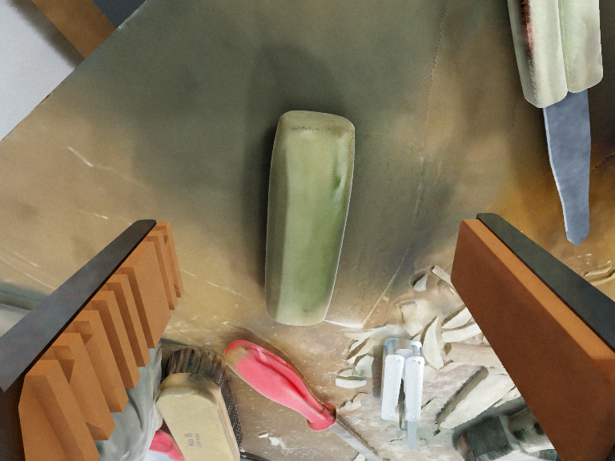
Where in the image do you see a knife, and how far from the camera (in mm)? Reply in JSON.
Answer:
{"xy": [544, 30], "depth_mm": 124}

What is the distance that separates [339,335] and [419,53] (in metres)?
0.179

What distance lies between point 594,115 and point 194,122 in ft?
0.567

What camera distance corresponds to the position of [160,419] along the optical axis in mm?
279

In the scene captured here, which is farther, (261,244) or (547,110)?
(261,244)

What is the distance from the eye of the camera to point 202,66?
0.144 meters

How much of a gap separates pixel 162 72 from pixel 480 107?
0.133 metres

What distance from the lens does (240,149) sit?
0.165 metres

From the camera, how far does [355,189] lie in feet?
0.585

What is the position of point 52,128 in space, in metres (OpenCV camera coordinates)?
(-0.112, -0.045, 0.159)

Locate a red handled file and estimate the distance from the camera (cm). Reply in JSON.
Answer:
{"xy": [276, 373], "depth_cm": 24.4}

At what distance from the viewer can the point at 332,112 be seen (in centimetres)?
15.5

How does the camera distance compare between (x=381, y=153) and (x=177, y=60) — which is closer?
(x=177, y=60)

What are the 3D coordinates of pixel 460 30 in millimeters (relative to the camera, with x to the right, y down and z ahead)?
(57, -75, 136)

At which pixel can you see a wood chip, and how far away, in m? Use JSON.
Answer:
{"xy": [415, 326], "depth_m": 0.240}

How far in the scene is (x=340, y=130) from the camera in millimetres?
142

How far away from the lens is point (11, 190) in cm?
17.8

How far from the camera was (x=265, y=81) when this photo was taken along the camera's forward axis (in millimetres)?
147

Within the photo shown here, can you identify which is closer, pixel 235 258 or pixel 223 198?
pixel 223 198

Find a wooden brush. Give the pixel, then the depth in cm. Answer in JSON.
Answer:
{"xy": [196, 412], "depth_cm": 24.7}

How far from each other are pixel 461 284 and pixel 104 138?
0.524 feet
